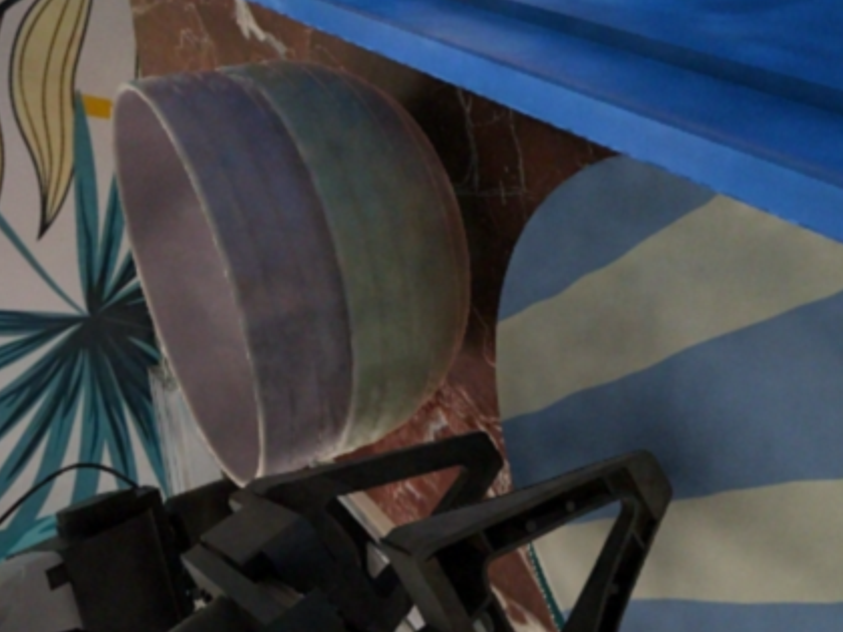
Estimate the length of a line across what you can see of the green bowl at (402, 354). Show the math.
True size ≈ 13.2 cm
Edge pixels: (318, 62), (410, 419)
Apparent size = √((410 − 318)² + (419 − 62)²) = 369 px
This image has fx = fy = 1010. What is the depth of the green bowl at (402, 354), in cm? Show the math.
Depth = focal length × true size / apparent size = 1010 × 13.2 / 369 = 36.1 cm
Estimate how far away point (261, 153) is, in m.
0.322
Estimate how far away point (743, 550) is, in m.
0.256
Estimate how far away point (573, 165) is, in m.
0.329
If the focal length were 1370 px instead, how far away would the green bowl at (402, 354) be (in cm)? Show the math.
Depth = focal length × true size / apparent size = 1370 × 13.2 / 369 = 49.0 cm
